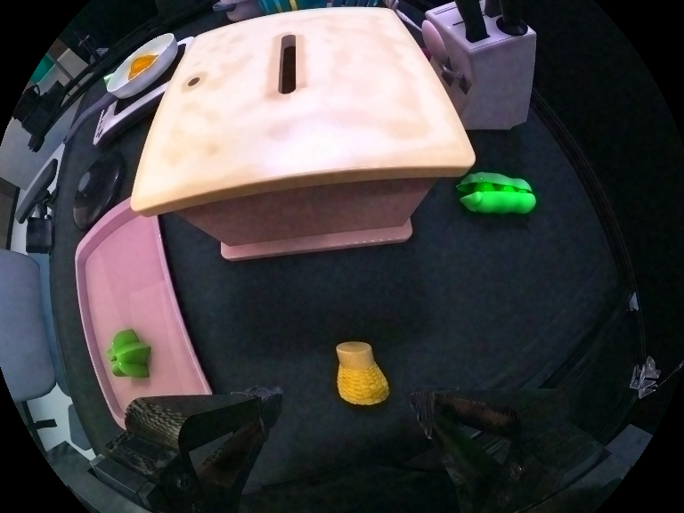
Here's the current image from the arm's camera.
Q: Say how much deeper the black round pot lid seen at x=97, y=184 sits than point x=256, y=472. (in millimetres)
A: 41
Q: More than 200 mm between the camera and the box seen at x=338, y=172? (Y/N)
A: N.
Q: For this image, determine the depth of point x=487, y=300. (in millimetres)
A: 179
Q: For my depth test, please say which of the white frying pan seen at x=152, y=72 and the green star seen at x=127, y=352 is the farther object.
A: white frying pan
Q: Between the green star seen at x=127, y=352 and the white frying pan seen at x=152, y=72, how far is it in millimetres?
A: 302
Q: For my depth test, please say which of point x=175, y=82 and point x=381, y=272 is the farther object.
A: point x=381, y=272
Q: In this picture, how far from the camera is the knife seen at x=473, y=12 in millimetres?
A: 83
